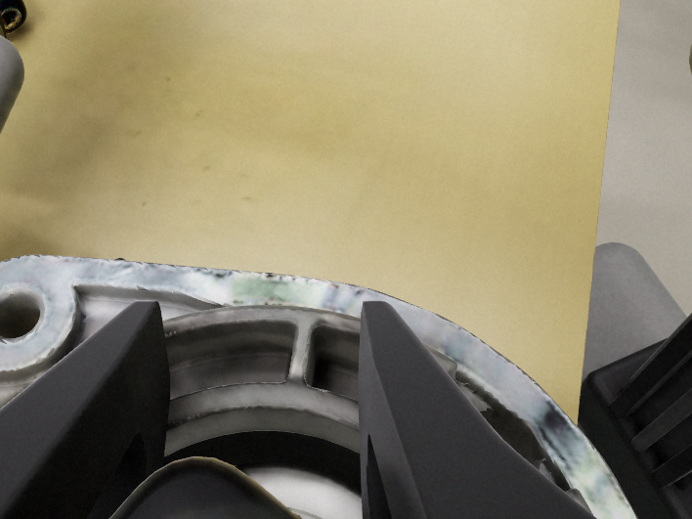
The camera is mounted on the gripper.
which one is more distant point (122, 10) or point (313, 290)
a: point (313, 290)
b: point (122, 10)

b

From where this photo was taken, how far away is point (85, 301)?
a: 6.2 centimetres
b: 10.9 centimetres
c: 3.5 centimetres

b

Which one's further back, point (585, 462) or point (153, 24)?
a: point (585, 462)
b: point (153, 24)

b

